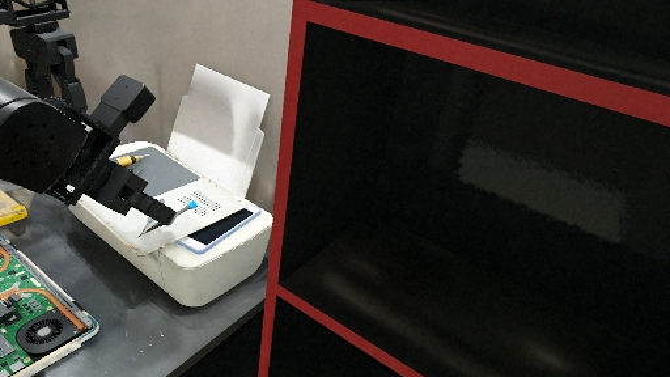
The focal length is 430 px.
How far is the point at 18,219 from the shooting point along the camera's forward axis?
0.87 m

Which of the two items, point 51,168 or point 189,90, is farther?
point 189,90

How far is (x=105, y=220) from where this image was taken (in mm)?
735

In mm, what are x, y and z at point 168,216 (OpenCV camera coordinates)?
(-254, 43, 656)

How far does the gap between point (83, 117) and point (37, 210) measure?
1.831 feet

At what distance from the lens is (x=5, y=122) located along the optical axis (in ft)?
1.14

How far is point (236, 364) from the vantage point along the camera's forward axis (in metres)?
0.83

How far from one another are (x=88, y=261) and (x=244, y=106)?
41.2 cm

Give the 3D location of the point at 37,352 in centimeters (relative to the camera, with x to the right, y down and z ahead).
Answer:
(-41.9, 23.1, 60.8)

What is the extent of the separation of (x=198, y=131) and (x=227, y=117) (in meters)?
0.09

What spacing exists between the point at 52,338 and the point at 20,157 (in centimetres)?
38.6

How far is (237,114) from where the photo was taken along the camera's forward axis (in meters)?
0.86

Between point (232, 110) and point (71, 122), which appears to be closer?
point (71, 122)

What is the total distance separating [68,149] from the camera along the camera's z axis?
42.0 centimetres

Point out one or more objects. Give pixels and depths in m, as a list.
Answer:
- phone [211,233]: 0.742 m
- printer paper [206,148]: 0.900 m

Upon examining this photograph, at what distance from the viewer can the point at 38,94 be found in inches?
30.45

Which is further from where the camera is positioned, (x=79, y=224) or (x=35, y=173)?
(x=79, y=224)

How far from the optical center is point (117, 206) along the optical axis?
0.56m
